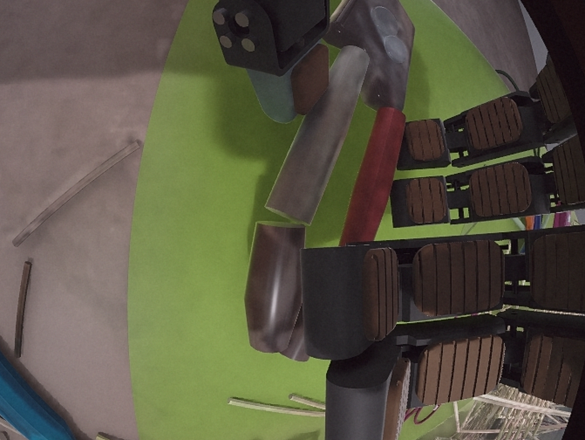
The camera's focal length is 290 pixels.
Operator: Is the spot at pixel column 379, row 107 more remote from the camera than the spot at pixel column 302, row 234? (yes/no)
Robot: Yes
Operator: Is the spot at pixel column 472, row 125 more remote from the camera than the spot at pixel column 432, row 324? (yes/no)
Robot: Yes
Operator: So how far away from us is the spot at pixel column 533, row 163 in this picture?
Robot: ~7.8 centimetres
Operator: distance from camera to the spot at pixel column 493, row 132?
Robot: ~8.8 centimetres
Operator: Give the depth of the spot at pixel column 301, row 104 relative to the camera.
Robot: ~8.1 centimetres
